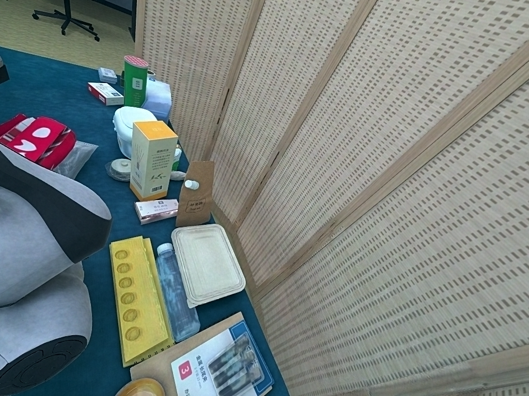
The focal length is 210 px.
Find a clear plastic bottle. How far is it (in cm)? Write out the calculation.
Position in the image: (177, 317)
Edge pixels: (167, 249), (187, 338)
Size in pixels = sqrt((187 - 167)^2 + (338 - 249)^2) = 91 px
True size ≈ 17.7 cm
Distance = focal length * true size / size in pixels = 210 * 17.7 / 91 = 40.8 cm
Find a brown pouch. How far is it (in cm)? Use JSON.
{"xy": [190, 203], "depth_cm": 52.5}
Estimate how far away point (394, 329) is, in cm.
57.7
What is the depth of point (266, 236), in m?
1.187
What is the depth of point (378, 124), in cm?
67.2
